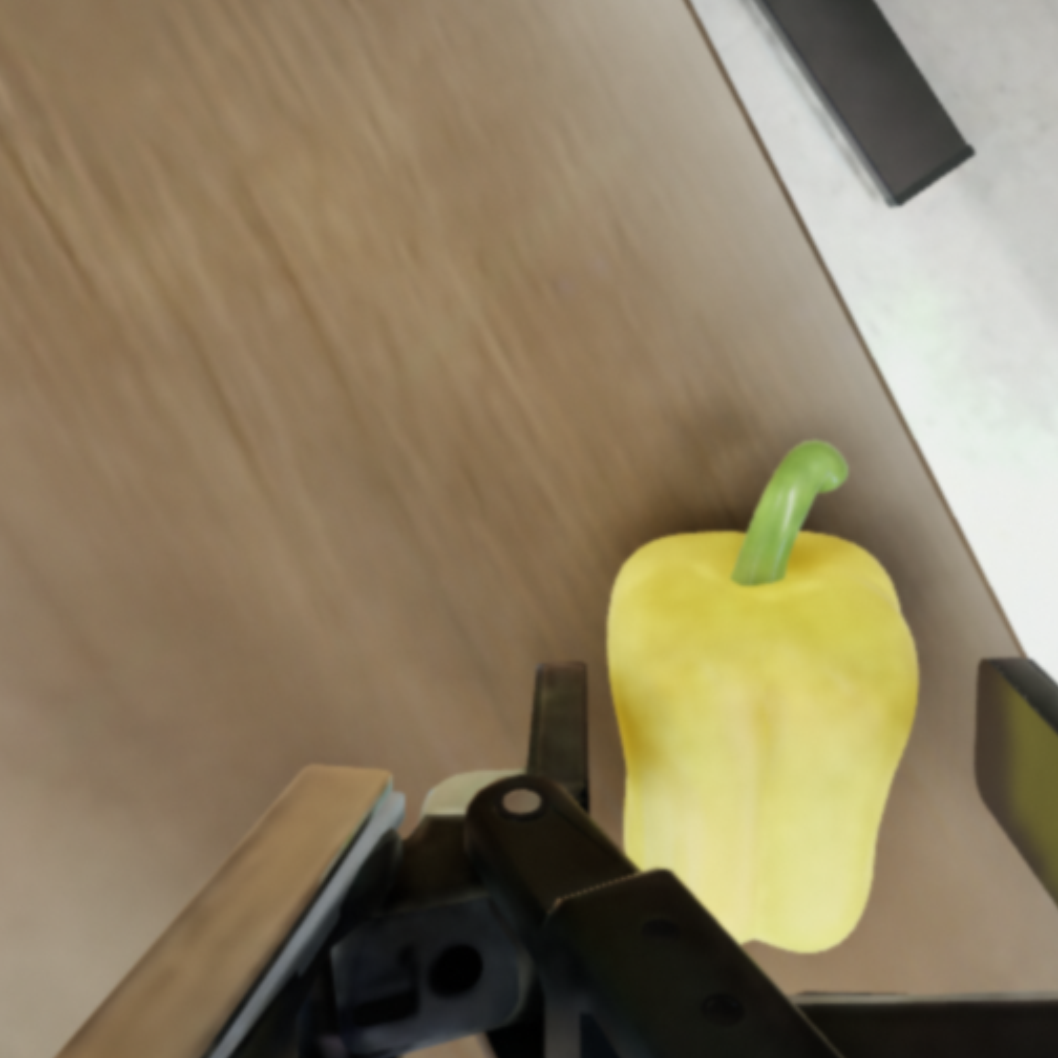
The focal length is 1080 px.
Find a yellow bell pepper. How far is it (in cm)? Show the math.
Position in the image: (727, 649)
Endpoints: (750, 523), (788, 950)
Size in the image = √((788 − 750)² + (950 − 523)²) = 429 px
Physical size ≈ 6.2 cm
Depth = focal length × physical size ÷ size in the image = 1080 × 6.2 ÷ 429 = 15.6 cm
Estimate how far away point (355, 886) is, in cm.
10.1
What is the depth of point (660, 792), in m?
0.15
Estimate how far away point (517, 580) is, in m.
0.18
